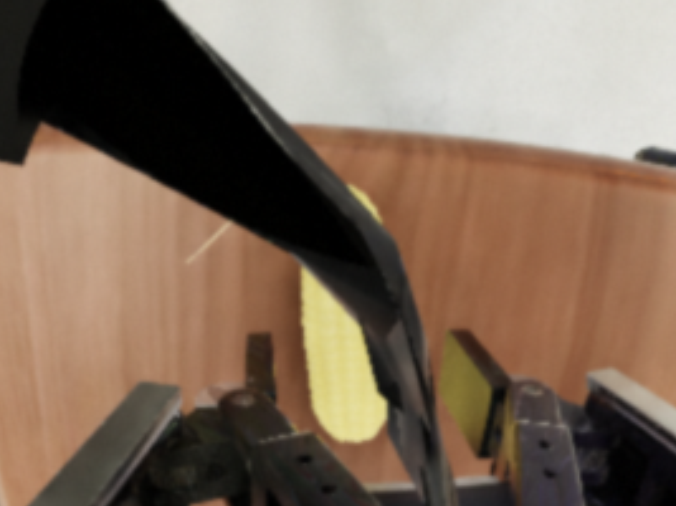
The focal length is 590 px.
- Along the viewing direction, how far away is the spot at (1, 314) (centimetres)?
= 19.2
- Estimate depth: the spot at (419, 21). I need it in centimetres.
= 92.0
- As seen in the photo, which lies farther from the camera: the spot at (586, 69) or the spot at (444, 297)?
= spot at (586, 69)
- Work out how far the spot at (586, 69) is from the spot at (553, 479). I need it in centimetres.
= 104.8
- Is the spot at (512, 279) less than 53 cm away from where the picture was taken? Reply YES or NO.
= YES.
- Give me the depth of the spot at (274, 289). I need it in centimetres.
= 20.3
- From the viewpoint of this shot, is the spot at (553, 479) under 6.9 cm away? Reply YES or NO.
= NO.
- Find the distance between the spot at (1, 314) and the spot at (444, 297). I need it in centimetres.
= 16.5
